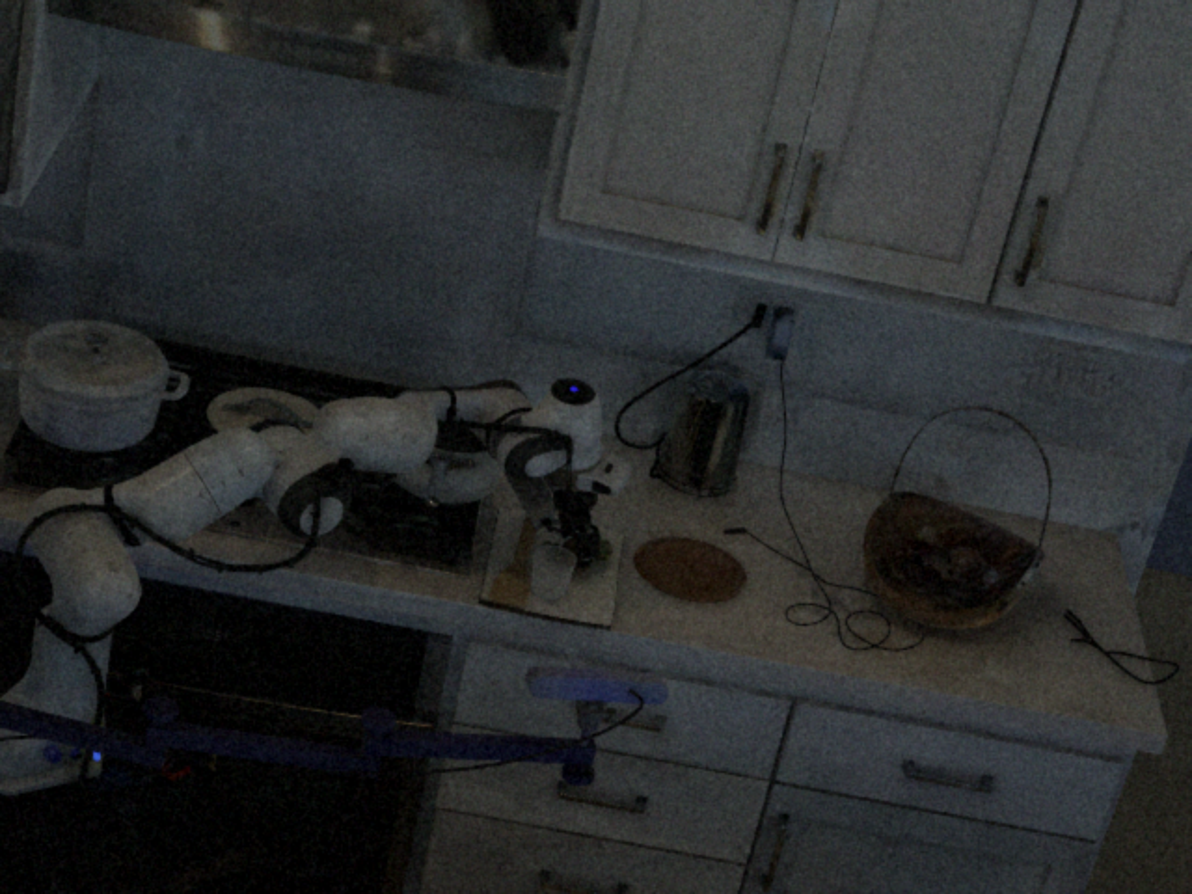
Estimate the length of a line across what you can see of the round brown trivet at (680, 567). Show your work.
True span ≈ 19.0 cm
Endpoints: (635, 556), (746, 584)
Apparent span = sqrt((746 - 635)^2 + (584 - 556)^2) = 114 px
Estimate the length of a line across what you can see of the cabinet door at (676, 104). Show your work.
True span ≈ 35.1 cm
Endpoints: (583, 86), (804, 131)
Apparent span = sqrt((804 - 583)^2 + (131 - 86)^2) = 226 px
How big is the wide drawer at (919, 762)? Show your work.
True span ≈ 54.8 cm
Endpoints: (784, 737), (1111, 799)
Apparent span = sqrt((1111 - 784)^2 + (799 - 737)^2) = 333 px
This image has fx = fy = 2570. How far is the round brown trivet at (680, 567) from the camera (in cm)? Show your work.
Depth = focal length * true span / apparent span = 2570 * 19.0 / 114 = 428.3 cm
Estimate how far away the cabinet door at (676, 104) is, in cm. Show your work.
Depth = focal length * true span / apparent span = 2570 * 35.1 / 226 = 399.1 cm
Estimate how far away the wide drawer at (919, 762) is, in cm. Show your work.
Depth = focal length * true span / apparent span = 2570 * 54.8 / 333 = 422.9 cm
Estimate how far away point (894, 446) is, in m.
4.598
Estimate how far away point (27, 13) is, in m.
3.696
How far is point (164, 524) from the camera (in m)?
3.621
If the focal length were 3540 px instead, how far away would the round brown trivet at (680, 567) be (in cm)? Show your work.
Depth = focal length * true span / apparent span = 3540 * 19.0 / 114 = 590.0 cm
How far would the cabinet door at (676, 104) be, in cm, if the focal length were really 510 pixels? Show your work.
Depth = focal length * true span / apparent span = 510 * 35.1 / 226 = 79.2 cm
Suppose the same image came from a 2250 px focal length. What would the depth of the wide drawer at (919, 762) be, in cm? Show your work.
Depth = focal length * true span / apparent span = 2250 * 54.8 / 333 = 370.3 cm
